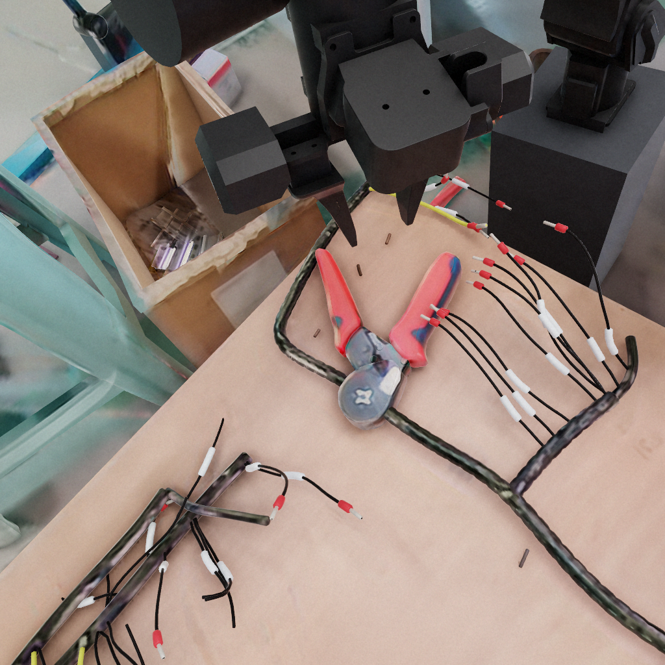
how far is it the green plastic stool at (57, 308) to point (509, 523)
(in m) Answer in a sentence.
The distance of the green plastic stool at (57, 308) from point (509, 523) is about 0.514 m.
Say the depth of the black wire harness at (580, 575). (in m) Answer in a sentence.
From the viewpoint of this photo, the black wire harness at (580, 575) is 0.361 m away.
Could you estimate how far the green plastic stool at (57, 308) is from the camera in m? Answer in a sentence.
In camera coordinates, the green plastic stool at (57, 308) has a depth of 0.619 m.
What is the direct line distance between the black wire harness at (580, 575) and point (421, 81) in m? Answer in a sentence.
The actual distance between the black wire harness at (580, 575) and point (421, 81) is close to 0.317 m.
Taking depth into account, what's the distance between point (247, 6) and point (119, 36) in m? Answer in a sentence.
The estimated distance from point (119, 36) to point (247, 6) is 1.185 m.
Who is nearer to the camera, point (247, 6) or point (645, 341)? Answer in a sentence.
Depth-wise, of point (247, 6) and point (645, 341), the nearer is point (247, 6).
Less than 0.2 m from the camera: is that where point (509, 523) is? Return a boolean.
false
